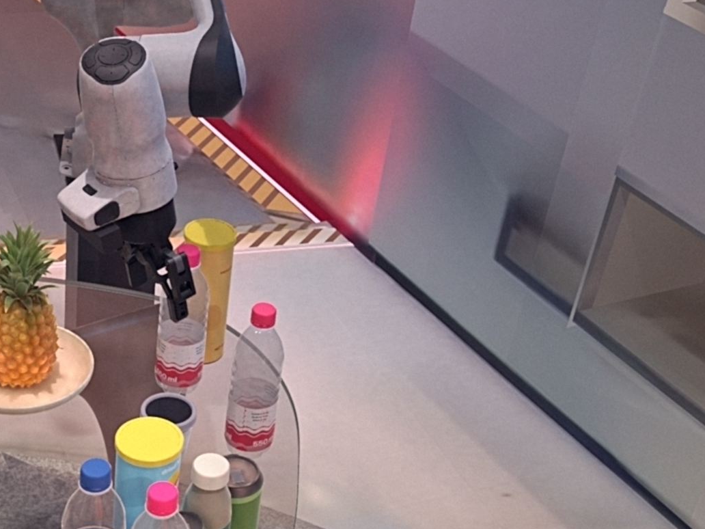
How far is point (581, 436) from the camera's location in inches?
93.18

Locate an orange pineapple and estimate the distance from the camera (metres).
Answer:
[12, 341], 1.606 metres

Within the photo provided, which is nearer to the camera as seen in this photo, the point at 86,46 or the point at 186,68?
the point at 186,68

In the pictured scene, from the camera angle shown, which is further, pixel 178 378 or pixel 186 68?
pixel 178 378

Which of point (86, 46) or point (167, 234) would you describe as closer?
point (167, 234)

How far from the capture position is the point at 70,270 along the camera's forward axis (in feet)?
7.449

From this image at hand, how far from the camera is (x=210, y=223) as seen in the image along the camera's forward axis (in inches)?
66.93

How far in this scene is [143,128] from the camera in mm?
1331

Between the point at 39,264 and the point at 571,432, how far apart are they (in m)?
1.180

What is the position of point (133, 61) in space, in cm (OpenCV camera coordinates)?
(-23.0, -21.3, 130.8)

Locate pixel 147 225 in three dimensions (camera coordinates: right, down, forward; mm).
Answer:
(-232, -44, 1409)

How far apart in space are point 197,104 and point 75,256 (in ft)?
2.859

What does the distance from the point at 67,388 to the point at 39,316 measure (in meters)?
0.116

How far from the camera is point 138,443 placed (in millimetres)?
1301

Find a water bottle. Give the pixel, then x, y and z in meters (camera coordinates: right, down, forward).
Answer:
(243,432), at (-0.137, 0.212, 1.566)

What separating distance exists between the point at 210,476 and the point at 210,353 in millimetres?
446

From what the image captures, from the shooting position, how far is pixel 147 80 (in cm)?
131.6

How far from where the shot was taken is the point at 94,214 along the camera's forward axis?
4.455 feet

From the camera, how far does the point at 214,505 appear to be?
133.9 cm
